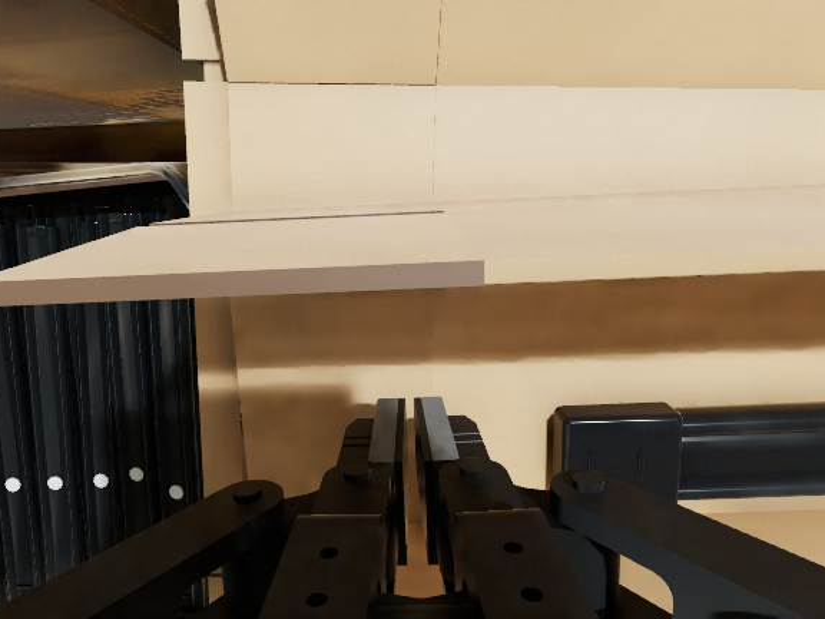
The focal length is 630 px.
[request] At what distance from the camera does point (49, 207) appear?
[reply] approx. 425 mm
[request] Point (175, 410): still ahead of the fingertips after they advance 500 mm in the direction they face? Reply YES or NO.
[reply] NO
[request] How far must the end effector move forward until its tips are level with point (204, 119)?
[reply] approx. 44 mm
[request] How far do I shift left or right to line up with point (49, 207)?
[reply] left: 238 mm
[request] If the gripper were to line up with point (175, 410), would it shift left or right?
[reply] left
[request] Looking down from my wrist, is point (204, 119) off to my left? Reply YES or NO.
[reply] YES
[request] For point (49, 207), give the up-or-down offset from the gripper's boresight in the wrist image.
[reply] up: 38 mm
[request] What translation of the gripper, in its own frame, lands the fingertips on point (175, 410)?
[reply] left: 154 mm, down: 98 mm, forward: 263 mm
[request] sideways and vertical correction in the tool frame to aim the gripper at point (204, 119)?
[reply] left: 58 mm, up: 78 mm
